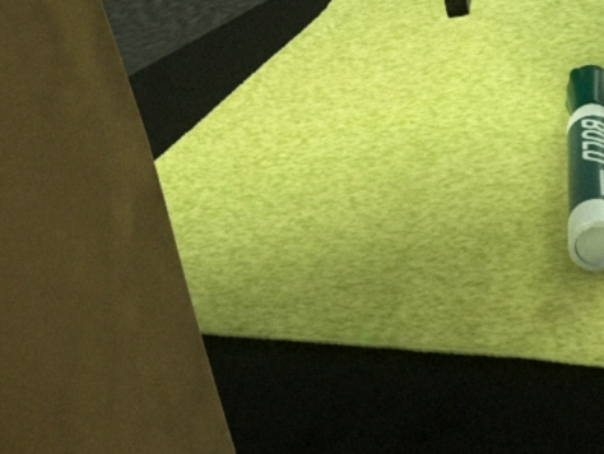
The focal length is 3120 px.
**Let me know the depth of the spot at pixel x=292, y=272. Report lengths in m. Format: JSON**
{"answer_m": 1.026}

**From where this photo was taken, how far away is the green marker at x=584, y=151 in m? Format: JSON**
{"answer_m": 1.010}

**For the spot at pixel x=537, y=452 and the spot at pixel x=403, y=95, which is farther from the camera? Format: JSON**
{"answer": "spot at pixel x=403, y=95"}

**Estimate the distance from the camera to the spot at pixel x=454, y=0. Report lengths in m. Format: JSON**
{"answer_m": 0.981}

**closer one? the spot at pixel x=106, y=351 / the spot at pixel x=500, y=251
Format: JSON**
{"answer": "spot at pixel x=106, y=351"}

**Distance of the spot at pixel x=176, y=380 from the lens in m? Format: JSON**
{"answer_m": 0.823}

